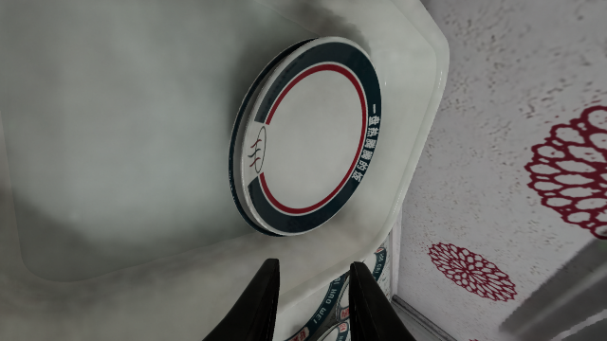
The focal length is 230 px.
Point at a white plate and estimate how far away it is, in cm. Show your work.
Pixel: (287, 137)
Opposite edges: (278, 233), (343, 37)
Size in the image = √((343 - 278)² + (233 - 37)²) = 206 px
True size ≈ 17.1 cm
Distance from the camera = focal length · true size / size in the image = 230 · 17.1 / 206 = 19.1 cm
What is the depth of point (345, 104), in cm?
23.1
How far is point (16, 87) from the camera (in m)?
0.101
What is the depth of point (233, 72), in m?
0.162
